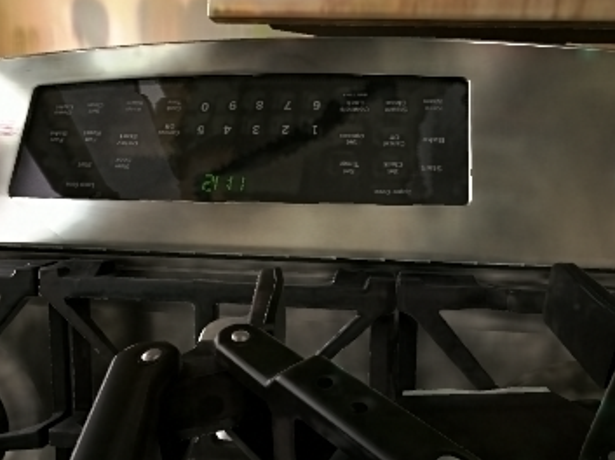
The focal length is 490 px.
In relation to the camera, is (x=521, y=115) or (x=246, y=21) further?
(x=246, y=21)

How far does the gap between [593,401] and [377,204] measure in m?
0.189

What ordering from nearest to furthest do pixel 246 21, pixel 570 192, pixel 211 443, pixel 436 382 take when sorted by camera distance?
pixel 570 192
pixel 211 443
pixel 436 382
pixel 246 21

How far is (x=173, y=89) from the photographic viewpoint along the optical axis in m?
0.334

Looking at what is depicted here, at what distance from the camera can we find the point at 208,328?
125 millimetres

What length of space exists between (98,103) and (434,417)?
32.5 cm

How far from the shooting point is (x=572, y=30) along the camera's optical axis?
1.506 feet

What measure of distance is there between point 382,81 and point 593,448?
0.883ft

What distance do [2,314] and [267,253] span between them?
6.76 inches

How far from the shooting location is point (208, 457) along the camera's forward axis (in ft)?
0.941

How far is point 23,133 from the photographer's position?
13.36 inches

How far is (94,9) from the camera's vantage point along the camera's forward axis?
51.46 inches

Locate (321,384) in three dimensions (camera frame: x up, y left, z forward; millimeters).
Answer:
(-28, -3, 88)

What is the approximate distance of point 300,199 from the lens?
0.294m

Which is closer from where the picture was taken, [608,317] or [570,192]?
[608,317]

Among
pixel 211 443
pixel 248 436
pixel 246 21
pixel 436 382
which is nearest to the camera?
pixel 248 436

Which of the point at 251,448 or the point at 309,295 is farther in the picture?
the point at 309,295

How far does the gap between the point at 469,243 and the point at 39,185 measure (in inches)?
10.90

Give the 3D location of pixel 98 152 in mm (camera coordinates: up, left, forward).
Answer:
(51, 138, 329)

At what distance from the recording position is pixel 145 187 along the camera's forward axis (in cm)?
31.5

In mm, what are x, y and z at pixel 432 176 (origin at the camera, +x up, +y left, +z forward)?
(31, -74, 284)

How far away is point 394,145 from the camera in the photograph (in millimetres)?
294

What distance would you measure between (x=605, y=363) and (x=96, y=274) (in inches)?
10.82
